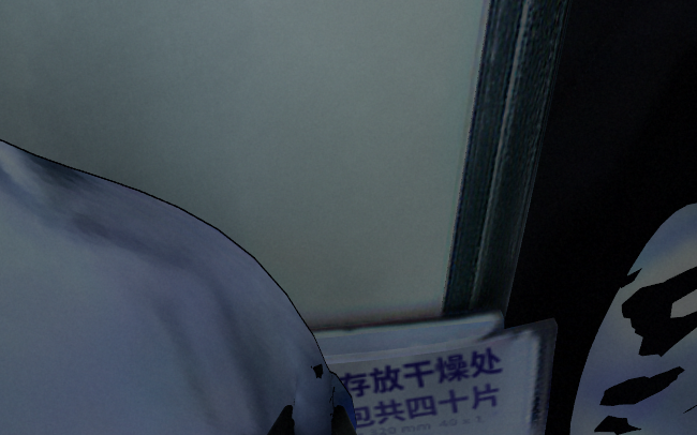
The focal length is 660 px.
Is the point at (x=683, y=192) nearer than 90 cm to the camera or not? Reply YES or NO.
YES.

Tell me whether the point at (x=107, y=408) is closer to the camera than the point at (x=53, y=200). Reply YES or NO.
NO.

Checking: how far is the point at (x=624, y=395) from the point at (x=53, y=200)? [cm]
44.0 cm.

